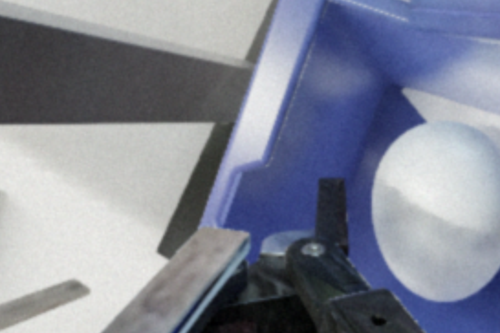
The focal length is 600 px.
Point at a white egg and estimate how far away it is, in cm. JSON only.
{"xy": [440, 214], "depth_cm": 16.4}
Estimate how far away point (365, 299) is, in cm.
9.7
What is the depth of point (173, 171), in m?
1.041
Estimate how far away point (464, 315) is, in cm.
21.5
